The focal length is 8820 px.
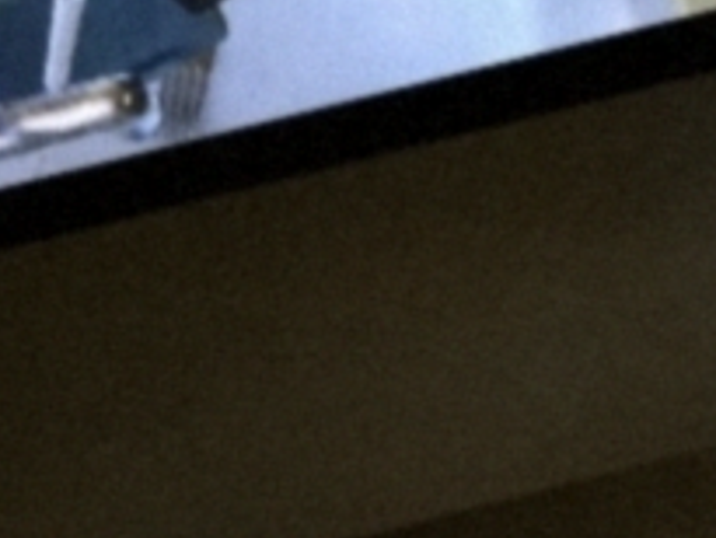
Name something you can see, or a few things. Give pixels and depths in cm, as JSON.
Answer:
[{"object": "faucet spout", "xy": [120, 110], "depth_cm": 397.2}]

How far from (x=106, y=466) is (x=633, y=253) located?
0.182m

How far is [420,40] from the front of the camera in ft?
14.402

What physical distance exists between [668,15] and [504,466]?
1420 millimetres

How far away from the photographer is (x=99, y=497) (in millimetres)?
2749

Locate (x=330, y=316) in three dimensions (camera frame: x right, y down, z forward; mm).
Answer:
(-8, 14, 2649)

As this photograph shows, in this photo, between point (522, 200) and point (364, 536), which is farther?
point (364, 536)

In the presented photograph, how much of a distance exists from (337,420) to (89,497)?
81 mm

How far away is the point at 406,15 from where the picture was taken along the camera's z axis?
172.99 inches

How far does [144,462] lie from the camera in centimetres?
272.9

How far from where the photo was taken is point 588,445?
2.834 m

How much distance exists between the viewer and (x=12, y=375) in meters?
2.621

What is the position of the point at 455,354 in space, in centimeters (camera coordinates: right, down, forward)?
(3.0, 2.6, 271.4)

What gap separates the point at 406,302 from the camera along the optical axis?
104.57 inches

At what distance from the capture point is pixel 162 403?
268.2 cm

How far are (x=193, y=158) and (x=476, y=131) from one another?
0.268 ft
